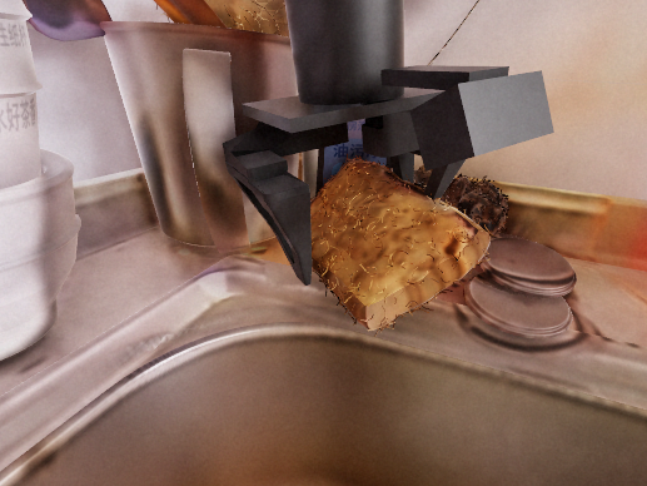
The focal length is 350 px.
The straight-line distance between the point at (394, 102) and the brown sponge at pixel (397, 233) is 75 millimetres.
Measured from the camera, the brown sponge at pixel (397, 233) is 209 millimetres away.
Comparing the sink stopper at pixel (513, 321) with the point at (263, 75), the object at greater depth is the point at (263, 75).
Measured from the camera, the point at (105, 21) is 234 millimetres away.
